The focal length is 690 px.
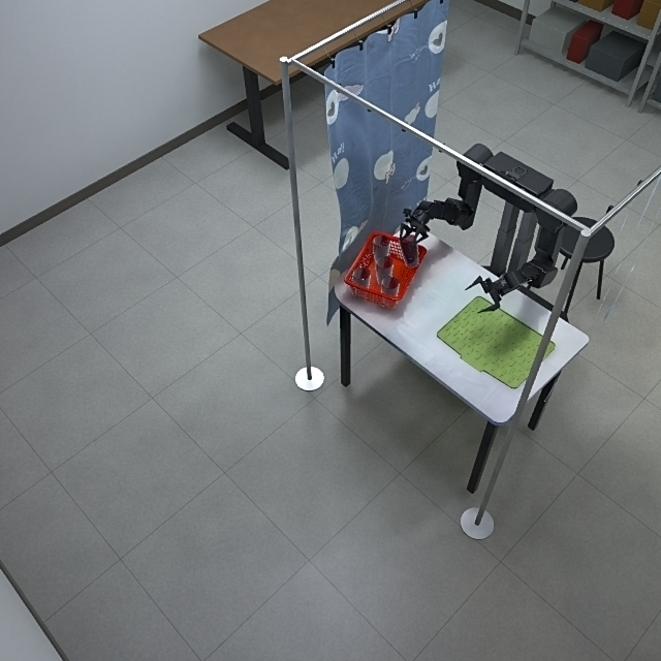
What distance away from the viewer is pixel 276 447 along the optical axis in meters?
3.443

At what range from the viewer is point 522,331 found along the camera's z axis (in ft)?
9.591

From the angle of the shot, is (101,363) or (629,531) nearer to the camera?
(629,531)

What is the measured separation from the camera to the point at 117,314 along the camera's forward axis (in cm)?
398.7

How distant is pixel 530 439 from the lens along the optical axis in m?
3.441

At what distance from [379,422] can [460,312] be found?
2.688 ft

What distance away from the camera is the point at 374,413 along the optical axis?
3550mm

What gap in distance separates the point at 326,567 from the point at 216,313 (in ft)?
5.221

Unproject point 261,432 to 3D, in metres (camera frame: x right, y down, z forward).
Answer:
(-0.346, 0.512, 3.498)

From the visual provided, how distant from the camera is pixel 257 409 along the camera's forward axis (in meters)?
3.580

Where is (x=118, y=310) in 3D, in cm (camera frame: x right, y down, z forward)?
(-122.4, -11.6, 400.5)

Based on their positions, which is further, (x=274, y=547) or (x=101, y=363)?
(x=101, y=363)

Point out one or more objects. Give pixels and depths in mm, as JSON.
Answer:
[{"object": "purple drinking glass", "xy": [409, 251], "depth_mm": 2914}]

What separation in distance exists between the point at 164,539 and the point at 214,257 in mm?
1766

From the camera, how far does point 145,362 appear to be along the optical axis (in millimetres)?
3778

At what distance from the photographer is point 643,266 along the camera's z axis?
4.124 meters

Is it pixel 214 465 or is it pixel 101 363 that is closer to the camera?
pixel 214 465

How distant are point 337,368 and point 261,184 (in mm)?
1578
